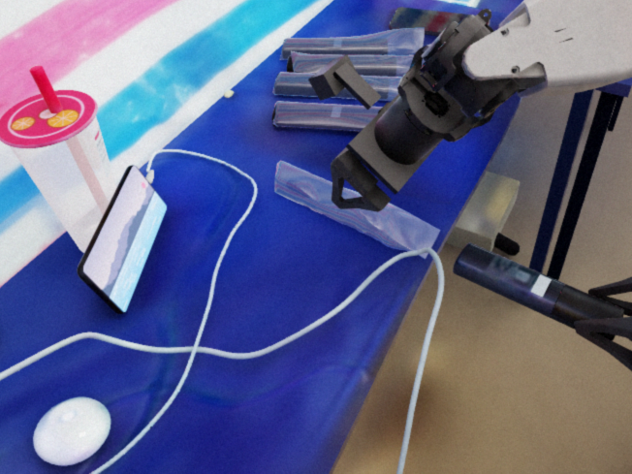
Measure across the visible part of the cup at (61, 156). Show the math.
Real size ≈ 8.1 cm
Edges: (32, 178), (99, 129)
Apparent size = √((99 − 32)² + (178 − 129)²) = 83 px
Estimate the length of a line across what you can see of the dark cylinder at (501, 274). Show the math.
Real size ≈ 10.7 cm
Edges: (458, 255), (557, 300)
Apparent size = √((557 − 458)² + (300 − 255)²) = 109 px
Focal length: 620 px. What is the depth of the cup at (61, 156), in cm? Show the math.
Depth = focal length × real size / apparent size = 620 × 8.1 / 83 = 60.5 cm
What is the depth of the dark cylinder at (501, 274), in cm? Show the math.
Depth = focal length × real size / apparent size = 620 × 10.7 / 109 = 60.9 cm
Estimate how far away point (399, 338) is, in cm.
149.1
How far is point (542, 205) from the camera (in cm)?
180.9
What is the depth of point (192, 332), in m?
0.624
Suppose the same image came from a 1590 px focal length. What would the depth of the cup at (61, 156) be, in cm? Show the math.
Depth = focal length × real size / apparent size = 1590 × 8.1 / 83 = 155.2 cm
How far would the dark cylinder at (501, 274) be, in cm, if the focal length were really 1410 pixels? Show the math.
Depth = focal length × real size / apparent size = 1410 × 10.7 / 109 = 138.4 cm
